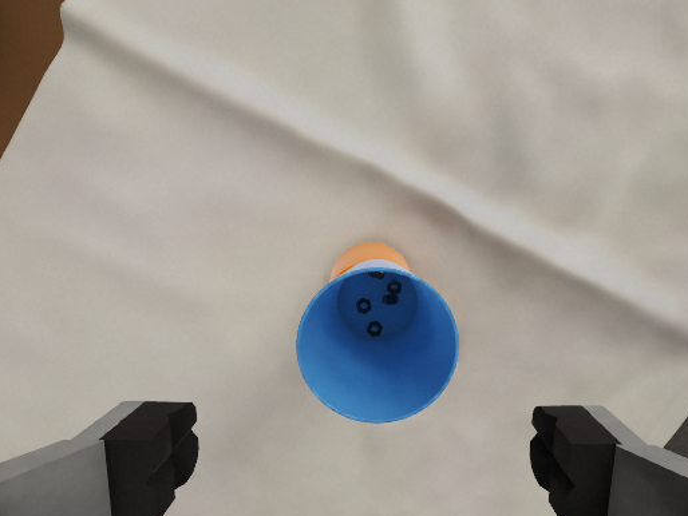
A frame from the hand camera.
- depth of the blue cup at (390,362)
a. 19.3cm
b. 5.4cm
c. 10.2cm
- a. 19.3cm
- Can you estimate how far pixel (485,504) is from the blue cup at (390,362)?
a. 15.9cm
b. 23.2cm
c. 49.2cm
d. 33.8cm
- b. 23.2cm
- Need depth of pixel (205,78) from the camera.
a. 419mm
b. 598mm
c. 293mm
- c. 293mm
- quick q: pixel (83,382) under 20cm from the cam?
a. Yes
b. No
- b. No
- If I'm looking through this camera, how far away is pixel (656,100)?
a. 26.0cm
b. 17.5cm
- a. 26.0cm
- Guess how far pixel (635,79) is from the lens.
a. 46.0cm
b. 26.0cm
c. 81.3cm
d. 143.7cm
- b. 26.0cm
